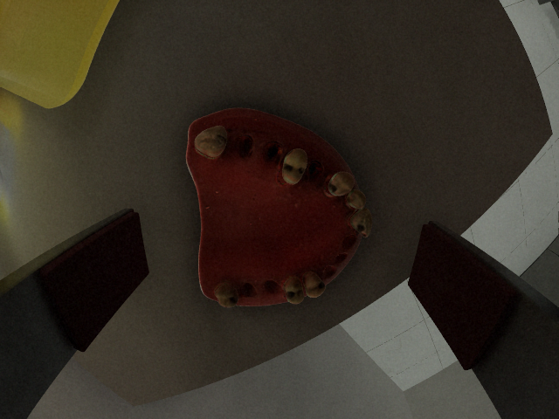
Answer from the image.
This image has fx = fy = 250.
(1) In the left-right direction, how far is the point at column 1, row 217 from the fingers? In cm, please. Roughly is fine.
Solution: From here, 23 cm to the left.
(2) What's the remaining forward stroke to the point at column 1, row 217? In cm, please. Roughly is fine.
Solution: 3 cm along the approach axis.
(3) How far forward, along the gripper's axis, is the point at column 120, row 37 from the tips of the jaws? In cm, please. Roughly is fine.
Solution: That'd be 3 cm.
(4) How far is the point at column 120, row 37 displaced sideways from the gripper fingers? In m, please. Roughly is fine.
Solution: 0.08 m to the left, more or less.
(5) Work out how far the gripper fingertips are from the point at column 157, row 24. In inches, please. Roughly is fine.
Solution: I'd put it at 4 in.
